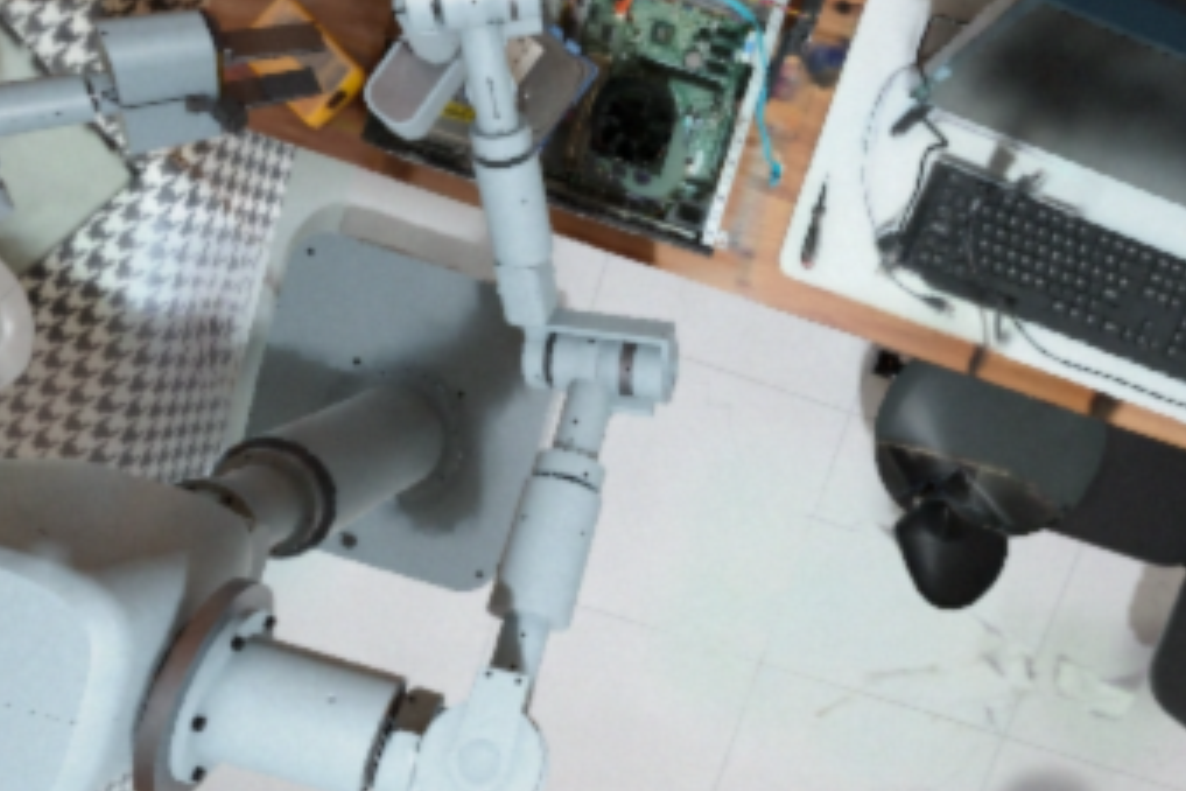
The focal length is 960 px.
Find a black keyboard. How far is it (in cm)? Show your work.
Location: (1145, 316)
Edge pixels: (1056, 331), (1098, 224)
Size in pixels = sqrt((1098 - 1056)**2 + (331 - 224)**2) = 115 px
Actual size ~ 14.1 cm
Distance from the camera = focal length * actual size / size in pixels = 960 * 14.1 / 115 = 117.7 cm
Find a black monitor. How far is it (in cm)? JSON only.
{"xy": [1145, 78], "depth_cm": 82.2}
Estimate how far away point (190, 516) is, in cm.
81.3
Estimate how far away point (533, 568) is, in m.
0.810
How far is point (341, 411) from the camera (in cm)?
142.5
